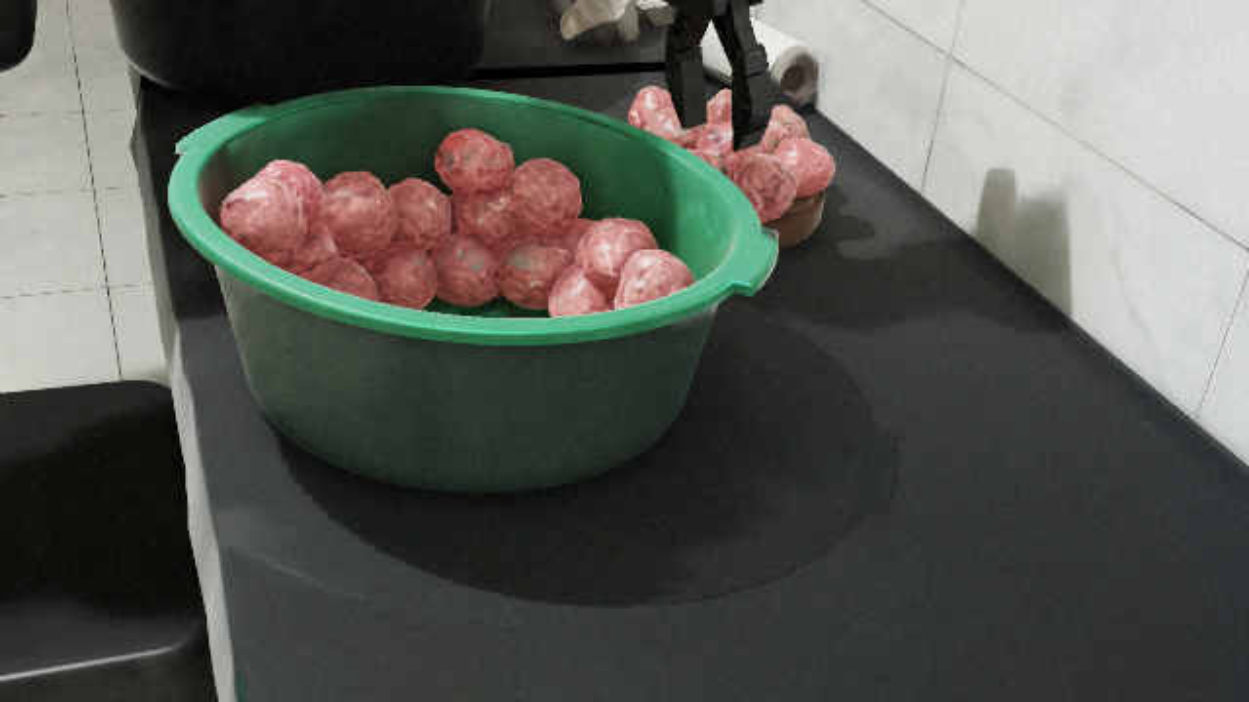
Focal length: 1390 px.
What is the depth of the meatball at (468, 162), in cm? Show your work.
Actual size ≈ 6.3 cm
Edge pixels: (439, 148), (505, 181)
Size in the image = sqrt((505 - 439)^2 + (181 - 148)^2) = 74 px
Distance = focal length * actual size / size in the image = 1390 * 6.3 / 74 = 118.3 cm
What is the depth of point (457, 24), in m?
1.630
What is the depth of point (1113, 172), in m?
1.239
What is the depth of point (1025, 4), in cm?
133.4
